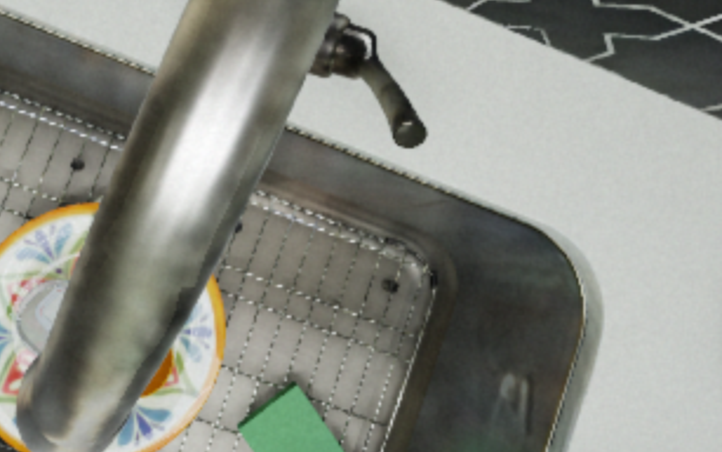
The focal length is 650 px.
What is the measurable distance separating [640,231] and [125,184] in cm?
54.2

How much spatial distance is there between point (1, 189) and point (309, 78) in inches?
14.94

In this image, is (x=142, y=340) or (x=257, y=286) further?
(x=257, y=286)

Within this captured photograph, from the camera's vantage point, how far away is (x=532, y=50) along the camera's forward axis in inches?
21.70

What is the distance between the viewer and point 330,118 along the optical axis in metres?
0.498

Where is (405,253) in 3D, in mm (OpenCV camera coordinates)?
(41, 28, 756)

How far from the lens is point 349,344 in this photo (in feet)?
2.422

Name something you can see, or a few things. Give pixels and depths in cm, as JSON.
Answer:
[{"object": "faucet", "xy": [165, 173], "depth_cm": 10.2}]

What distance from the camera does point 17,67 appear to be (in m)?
0.592

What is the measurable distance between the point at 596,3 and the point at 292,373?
0.478 meters

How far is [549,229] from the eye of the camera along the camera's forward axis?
22.50 inches

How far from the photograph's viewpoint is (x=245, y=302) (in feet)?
2.384

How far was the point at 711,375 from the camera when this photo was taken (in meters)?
0.607

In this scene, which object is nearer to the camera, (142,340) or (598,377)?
(142,340)

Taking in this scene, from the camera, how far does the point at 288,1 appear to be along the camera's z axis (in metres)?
0.101

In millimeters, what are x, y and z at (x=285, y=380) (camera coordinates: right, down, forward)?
(-87, 163, 717)

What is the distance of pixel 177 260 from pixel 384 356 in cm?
68.2
